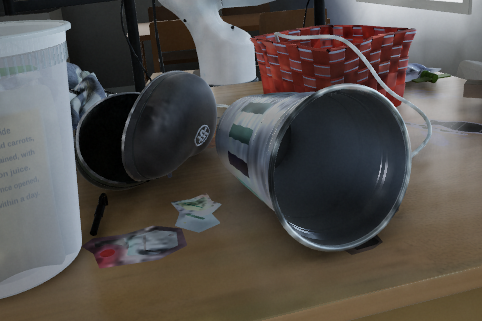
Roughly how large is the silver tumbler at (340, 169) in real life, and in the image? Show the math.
Real size ≈ 11.2 cm
Endpoints: (268, 93), (389, 220)
Size in the image = √((389 - 268)² + (220 - 93)²) = 175 px
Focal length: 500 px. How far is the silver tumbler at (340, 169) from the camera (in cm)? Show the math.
Distance = focal length · real size / size in the image = 500 · 11.2 / 175 = 32.0 cm
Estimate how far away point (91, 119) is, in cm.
41.9
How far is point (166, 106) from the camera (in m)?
0.365
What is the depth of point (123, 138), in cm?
34.4
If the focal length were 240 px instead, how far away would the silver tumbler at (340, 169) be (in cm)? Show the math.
Distance = focal length · real size / size in the image = 240 · 11.2 / 175 = 15.4 cm
